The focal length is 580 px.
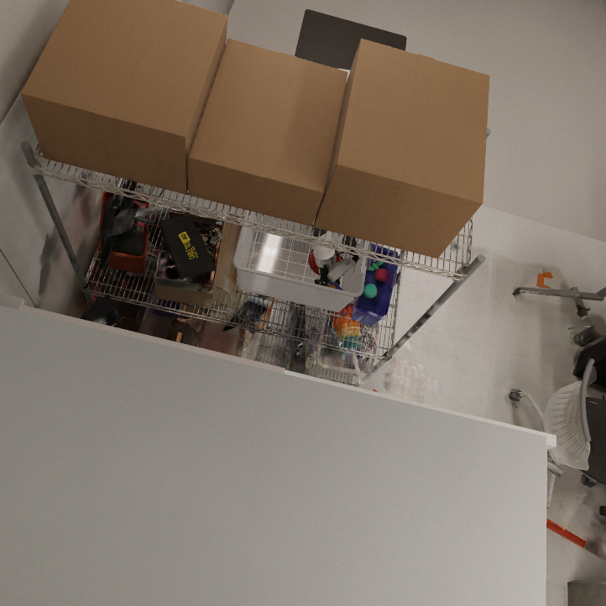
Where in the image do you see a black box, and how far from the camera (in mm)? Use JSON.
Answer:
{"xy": [175, 233], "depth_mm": 2269}

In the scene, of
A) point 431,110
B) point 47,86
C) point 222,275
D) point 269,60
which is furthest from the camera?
point 222,275

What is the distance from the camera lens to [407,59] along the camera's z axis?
1.673m

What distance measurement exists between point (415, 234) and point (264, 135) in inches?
20.38

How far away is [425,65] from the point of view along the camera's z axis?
1.674 m

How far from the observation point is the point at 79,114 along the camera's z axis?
4.858 ft

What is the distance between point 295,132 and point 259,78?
0.214 m

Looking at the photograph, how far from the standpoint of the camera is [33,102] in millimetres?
1472

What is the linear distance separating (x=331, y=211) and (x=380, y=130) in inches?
10.29

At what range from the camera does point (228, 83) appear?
5.533 ft

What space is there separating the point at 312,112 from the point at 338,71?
0.632 feet

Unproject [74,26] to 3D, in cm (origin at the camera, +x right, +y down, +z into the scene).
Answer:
(-61.9, -74.9, 156.8)

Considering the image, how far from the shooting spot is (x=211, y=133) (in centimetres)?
160.3

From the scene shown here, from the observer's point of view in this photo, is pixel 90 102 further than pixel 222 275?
No

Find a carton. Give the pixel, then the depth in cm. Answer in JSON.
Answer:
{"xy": [248, 156], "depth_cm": 159.3}

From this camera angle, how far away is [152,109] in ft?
4.926

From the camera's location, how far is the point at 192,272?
224.1 cm

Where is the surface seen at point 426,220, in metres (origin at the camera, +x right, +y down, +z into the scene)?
(0.348, -0.233, 1.615)
